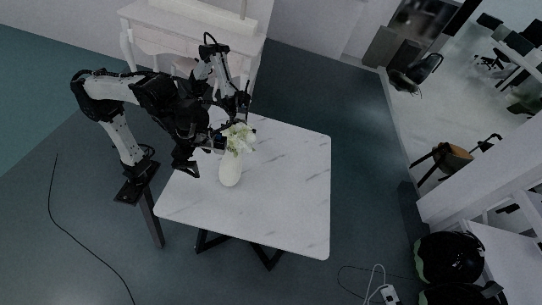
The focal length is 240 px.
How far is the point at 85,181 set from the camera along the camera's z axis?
1.683 metres

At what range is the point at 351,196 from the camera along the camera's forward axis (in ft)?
7.115

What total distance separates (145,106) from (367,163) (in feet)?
7.695

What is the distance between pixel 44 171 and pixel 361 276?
230.5cm

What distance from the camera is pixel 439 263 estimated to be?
1.652m

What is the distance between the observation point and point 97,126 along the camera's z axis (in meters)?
1.997

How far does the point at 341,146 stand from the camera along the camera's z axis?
8.474ft

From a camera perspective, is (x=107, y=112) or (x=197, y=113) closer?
(x=197, y=113)

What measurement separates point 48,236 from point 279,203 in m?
1.409

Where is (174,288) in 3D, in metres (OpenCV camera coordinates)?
(-0.561, 0.786, 1.408)

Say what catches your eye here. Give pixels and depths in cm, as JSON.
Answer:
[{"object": "black backpack", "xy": [452, 258], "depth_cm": 159.3}, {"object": "white vase", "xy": [229, 163], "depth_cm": 93.8}, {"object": "white power strip", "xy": [389, 290], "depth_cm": 167.4}]

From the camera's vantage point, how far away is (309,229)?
40.19 inches

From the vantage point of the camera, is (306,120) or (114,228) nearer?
(114,228)

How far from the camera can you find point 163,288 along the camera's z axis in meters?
1.395

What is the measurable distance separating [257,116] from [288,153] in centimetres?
30.1

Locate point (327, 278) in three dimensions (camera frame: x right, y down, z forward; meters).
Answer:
(0.383, 0.855, 1.657)

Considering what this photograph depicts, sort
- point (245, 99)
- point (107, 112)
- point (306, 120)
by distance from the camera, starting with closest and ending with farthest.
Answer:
1. point (107, 112)
2. point (245, 99)
3. point (306, 120)

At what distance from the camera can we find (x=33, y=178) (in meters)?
1.613
